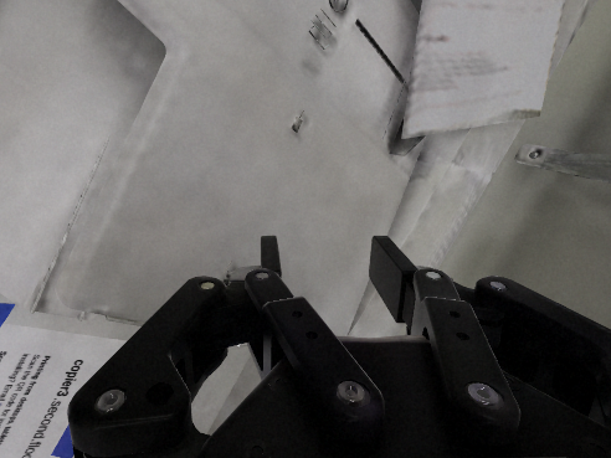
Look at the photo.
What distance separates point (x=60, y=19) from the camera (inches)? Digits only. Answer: 7.9
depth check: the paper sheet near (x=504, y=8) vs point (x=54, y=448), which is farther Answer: point (x=54, y=448)
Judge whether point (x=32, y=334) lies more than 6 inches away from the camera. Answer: Yes.
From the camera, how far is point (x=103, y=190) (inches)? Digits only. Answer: 6.7
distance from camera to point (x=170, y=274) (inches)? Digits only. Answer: 7.9
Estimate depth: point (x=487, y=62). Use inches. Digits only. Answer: 11.9
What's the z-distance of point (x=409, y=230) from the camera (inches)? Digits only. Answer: 13.1
